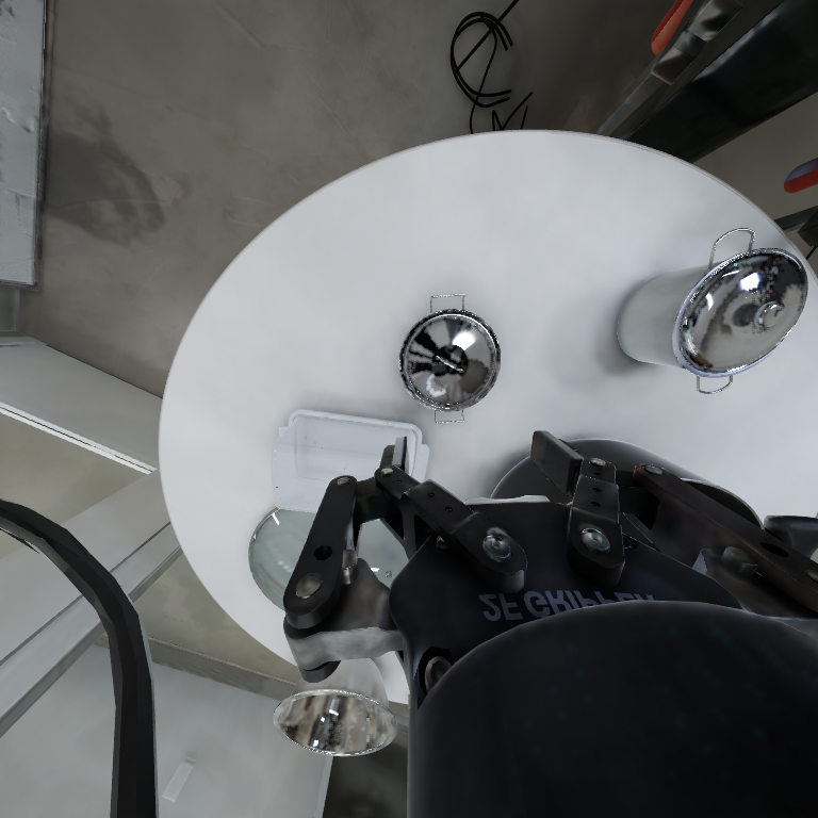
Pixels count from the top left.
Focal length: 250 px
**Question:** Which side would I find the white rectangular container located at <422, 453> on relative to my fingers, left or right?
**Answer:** Left.

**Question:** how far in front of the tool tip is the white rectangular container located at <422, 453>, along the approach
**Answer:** 113 mm.

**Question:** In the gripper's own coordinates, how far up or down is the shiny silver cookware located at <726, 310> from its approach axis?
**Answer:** 83 mm up.

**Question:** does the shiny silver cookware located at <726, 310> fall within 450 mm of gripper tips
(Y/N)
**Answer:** Y.

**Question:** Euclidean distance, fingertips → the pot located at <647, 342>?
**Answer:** 216 mm.

